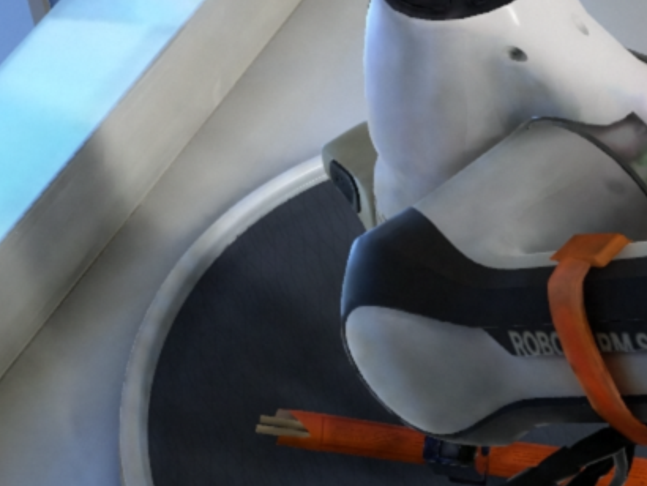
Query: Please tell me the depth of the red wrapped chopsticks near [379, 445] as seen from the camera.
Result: Estimated at 95.4 cm.
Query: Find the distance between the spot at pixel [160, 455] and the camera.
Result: 101.4 cm.
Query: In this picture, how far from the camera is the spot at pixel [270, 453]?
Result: Around 101.1 cm.
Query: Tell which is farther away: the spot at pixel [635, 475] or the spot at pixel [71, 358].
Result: Looks like the spot at pixel [71, 358].
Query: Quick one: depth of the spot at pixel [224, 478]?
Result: Approximately 100.1 cm.
